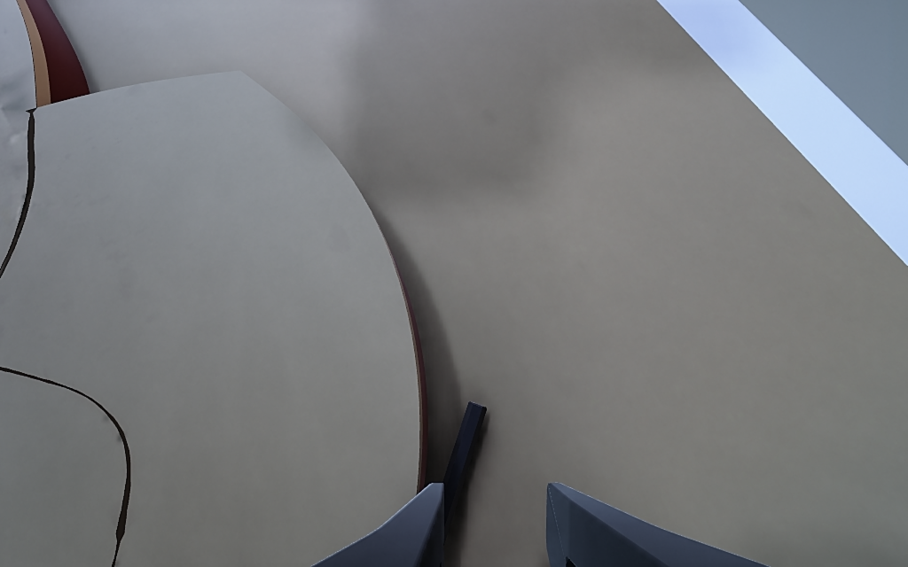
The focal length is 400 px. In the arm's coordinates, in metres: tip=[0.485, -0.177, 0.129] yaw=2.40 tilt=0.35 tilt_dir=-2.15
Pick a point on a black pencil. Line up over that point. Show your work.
Black pencil: pixel (467, 439)
Spot straight below the gripper: (488, 463)
Gap right in the image ≈ -0.007 m
Gap up in the image ≈ 0.009 m
Image right, in the arm's axes = (cos(yaw), sin(yaw)) = (cos(2.40), sin(2.40)) = (-0.737, 0.675)
Image up, in the arm's axes = (-sin(yaw), cos(yaw)) = (-0.675, -0.737)
Move = gap right × image right + gap up × image up = -0.007 × (-0.737, 0.675) + 0.009 × (-0.675, -0.737) = (-0.001, -0.011) m
Goal = tip + move = (0.485, -0.177) + (-0.001, -0.011) = (0.484, -0.188) m
Distance to move = √((-0.001)² + (-0.011)²) = 0.011 m
Already lined up (within 0.02 m)? 0.011 < 0.02, so yes
